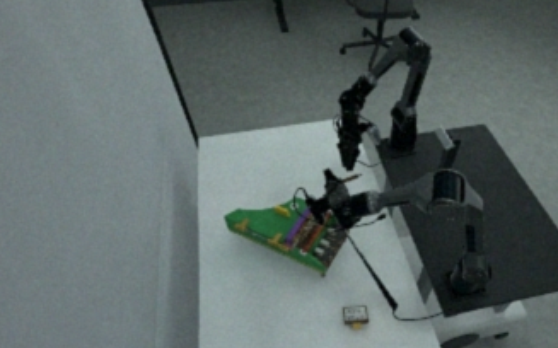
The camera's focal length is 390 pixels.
distance from camera to the case at column 294, row 249? Reply in plain English. I'd say 116.3 cm.
distance from camera to the lid at column 279, row 219? Reply in plain English. I'd say 123.7 cm.
distance from camera to the spot at pixel column 398, row 127? Reply in plain English. I'd say 135.8 cm.
distance from camera to the spot at pixel column 354, row 91? Reply in plain English. I'd say 120.3 cm.
distance from camera to the spot at pixel column 348, row 116? Reply in plain English. I'd say 118.7 cm.
distance from camera to the spot at pixel column 304, row 212? Reply in plain English. I'd say 120.9 cm.
What's the distance from my viewpoint to the spot at pixel column 337, row 200? Reply in plain English. Estimated at 92.8 cm.
